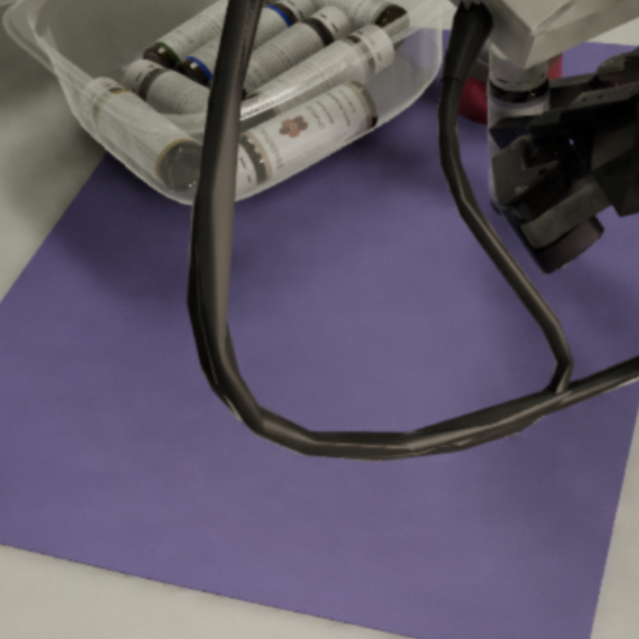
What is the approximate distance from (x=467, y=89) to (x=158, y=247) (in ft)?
0.500

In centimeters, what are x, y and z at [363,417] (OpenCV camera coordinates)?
(1.6, 3.5, 45.9)

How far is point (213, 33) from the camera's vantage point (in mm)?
609

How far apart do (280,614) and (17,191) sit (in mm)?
260

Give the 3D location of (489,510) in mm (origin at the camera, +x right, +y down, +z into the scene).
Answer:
(56, 63, 424)

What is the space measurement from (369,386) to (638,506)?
0.346ft

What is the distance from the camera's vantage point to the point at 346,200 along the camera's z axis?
544mm

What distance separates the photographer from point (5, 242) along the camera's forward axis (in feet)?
1.821

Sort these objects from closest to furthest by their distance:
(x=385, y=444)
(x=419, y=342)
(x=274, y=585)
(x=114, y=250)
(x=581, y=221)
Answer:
1. (x=385, y=444)
2. (x=581, y=221)
3. (x=274, y=585)
4. (x=419, y=342)
5. (x=114, y=250)

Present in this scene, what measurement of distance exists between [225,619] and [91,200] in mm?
226

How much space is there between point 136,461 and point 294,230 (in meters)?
0.129

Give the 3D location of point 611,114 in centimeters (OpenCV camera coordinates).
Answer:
(9.1, -6.4, 39.4)

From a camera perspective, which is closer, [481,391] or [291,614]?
[291,614]

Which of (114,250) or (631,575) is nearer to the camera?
(631,575)

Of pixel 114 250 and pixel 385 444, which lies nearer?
pixel 385 444

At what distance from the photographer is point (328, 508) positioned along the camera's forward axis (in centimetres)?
43.3

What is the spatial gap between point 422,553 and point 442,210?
0.555ft

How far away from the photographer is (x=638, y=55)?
415 millimetres

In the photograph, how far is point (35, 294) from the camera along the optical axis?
52.7 centimetres

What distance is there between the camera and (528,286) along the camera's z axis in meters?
0.296

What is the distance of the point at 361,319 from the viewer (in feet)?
1.620

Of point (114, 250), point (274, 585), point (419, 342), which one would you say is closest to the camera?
point (274, 585)

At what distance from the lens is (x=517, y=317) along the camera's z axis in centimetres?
48.4
